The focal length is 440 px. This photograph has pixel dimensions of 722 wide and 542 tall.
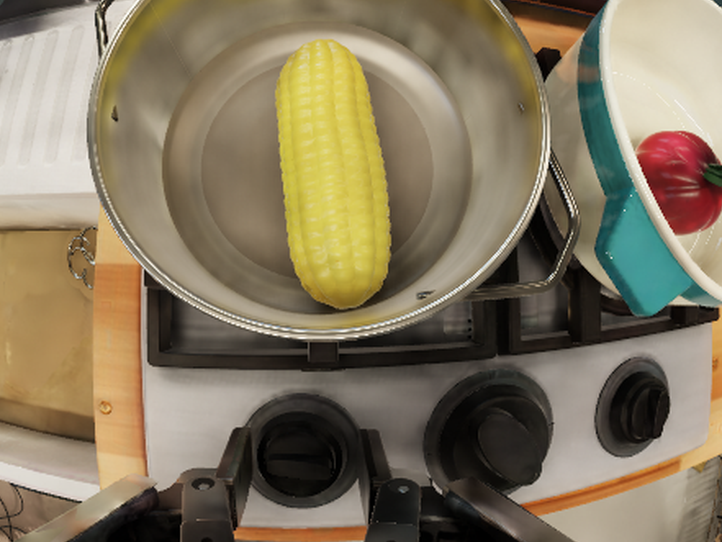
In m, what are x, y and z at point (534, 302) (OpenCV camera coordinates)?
(0.076, 0.014, 0.184)

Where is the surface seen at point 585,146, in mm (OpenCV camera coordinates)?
(72, -38, 125)

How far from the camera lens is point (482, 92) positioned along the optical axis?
134 mm

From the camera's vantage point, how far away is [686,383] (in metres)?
0.191

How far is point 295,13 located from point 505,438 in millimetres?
178

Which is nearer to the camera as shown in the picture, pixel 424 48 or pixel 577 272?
pixel 424 48

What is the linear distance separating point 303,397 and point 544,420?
0.324ft

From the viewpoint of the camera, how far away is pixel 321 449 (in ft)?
0.506

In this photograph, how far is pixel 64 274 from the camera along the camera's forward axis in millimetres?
263

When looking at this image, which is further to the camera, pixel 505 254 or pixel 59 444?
pixel 59 444

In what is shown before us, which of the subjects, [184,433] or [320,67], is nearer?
[320,67]

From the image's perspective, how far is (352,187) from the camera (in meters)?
0.124

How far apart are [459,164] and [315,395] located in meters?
0.104

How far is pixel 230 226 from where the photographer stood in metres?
0.151

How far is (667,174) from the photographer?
0.442 feet

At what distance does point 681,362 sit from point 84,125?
33.6 cm

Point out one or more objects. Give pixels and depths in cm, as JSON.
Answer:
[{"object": "red vegetable", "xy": [686, 177], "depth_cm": 13.1}, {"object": "yellow corn toy", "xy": [323, 233], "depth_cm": 12.3}]

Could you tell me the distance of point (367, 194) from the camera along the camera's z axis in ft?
0.413
